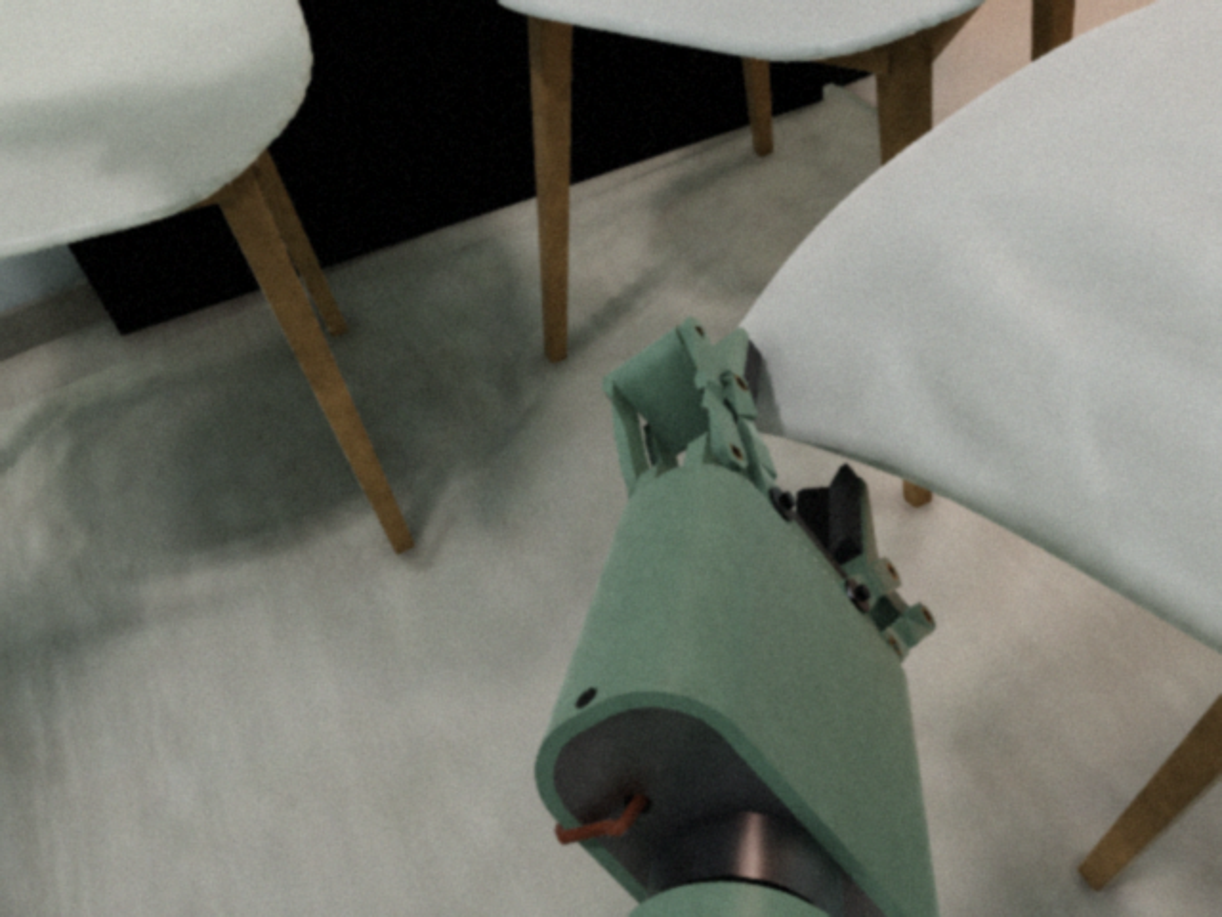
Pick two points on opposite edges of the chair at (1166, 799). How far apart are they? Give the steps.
Physical size ≈ 2.6 cm
Edges: (1146, 783), (1185, 815)
Apparent size = sqrt((1185 - 1146)^2 + (815 - 783)^2) = 50 px
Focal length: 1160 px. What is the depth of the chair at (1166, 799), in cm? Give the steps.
Depth = focal length * physical size / apparent size = 1160 * 2.6 / 50 = 60.3 cm
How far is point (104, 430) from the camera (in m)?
1.164
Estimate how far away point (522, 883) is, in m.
0.777
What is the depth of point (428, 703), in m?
0.885
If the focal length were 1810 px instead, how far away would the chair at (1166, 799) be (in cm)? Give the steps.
Depth = focal length * physical size / apparent size = 1810 * 2.6 / 50 = 94.1 cm
